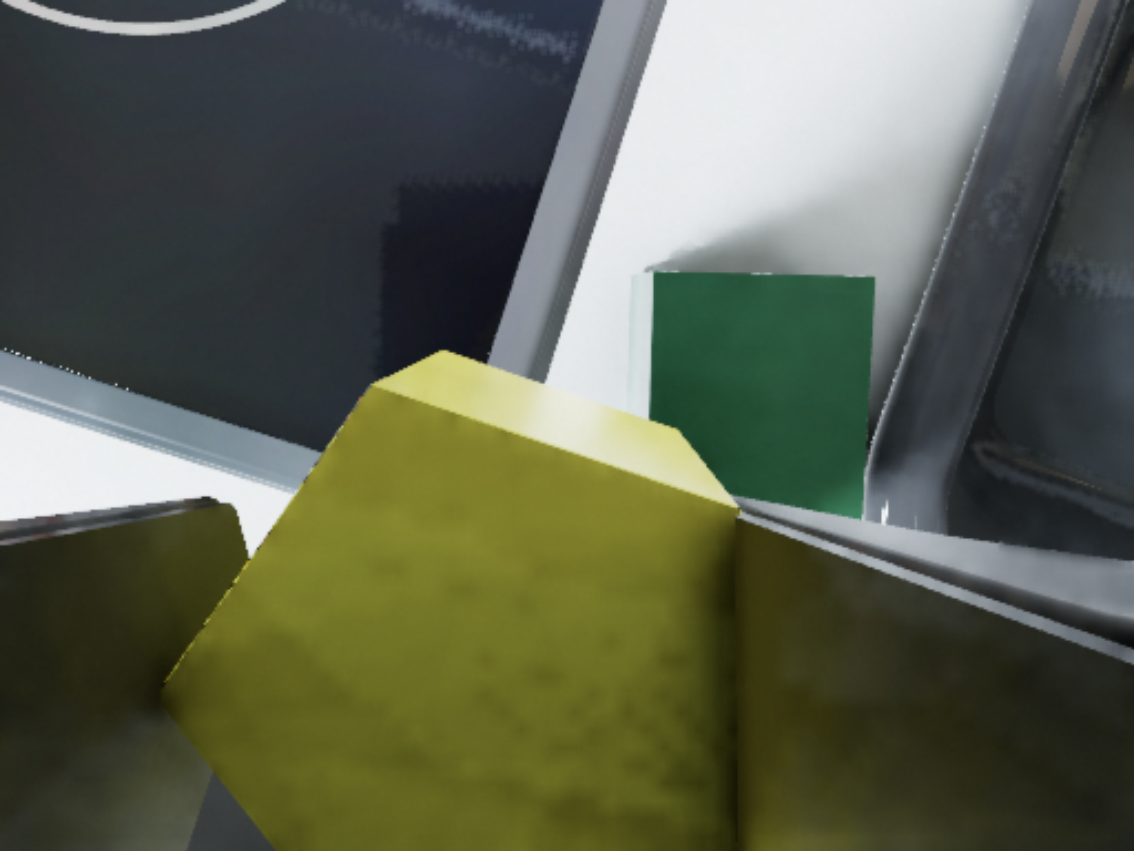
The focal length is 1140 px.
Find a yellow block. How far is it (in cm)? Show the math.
Location: (545, 659)
Edges: (221, 600), (734, 600)
Apparent size = 734 - 221 = 513 px
Real size ~ 3.3 cm
Depth = focal length * real size / apparent size = 1140 * 3.3 / 513 = 7.3 cm
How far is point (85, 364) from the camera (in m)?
0.168
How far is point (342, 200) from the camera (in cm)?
16.5
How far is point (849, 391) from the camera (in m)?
0.135
